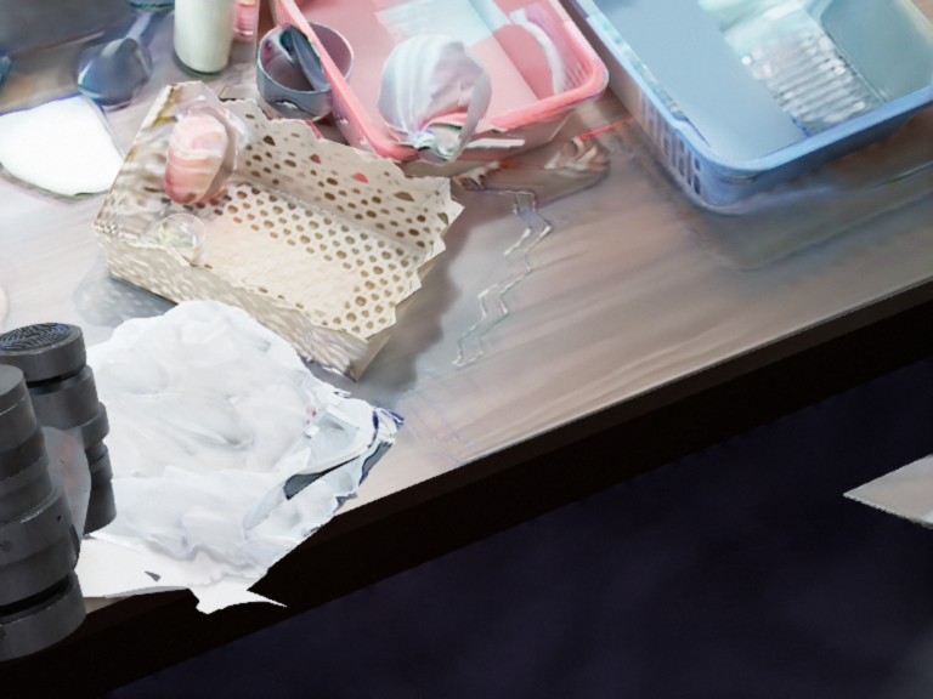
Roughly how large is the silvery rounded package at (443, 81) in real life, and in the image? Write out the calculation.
Physical span ≈ 11.4 cm
Opposite edges: (394, 138), (472, 49)
Apparent span = √((472 - 394)² + (138 - 49)²) = 118 px
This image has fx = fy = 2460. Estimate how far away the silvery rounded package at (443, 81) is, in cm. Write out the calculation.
Depth = focal length · physical span / apparent span = 2460 · 11.4 / 118 = 237.7 cm
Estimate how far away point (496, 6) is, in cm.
246.8
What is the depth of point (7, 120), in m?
2.332
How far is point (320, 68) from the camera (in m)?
2.315
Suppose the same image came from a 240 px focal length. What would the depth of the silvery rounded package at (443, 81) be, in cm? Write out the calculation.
Depth = focal length · physical span / apparent span = 240 · 11.4 / 118 = 23.2 cm
